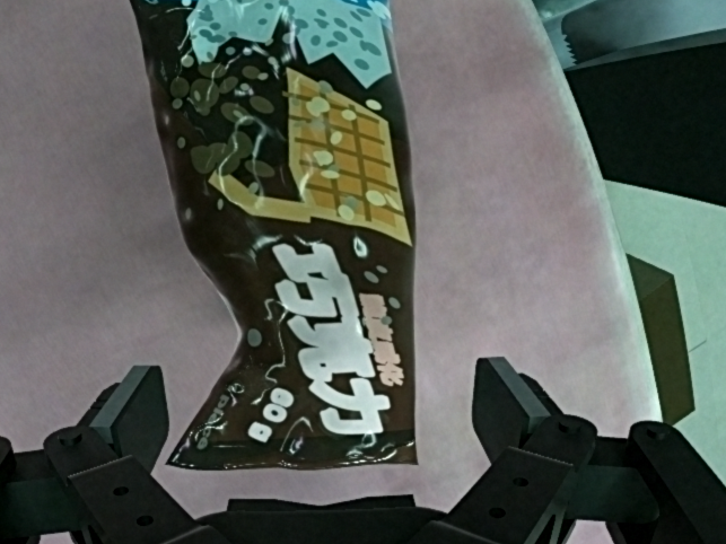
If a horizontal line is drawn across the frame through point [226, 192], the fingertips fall below it.
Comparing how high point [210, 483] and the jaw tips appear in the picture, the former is lower.
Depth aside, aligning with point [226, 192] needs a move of 3 cm to the left and 5 cm up.
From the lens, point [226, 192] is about 16 cm away.
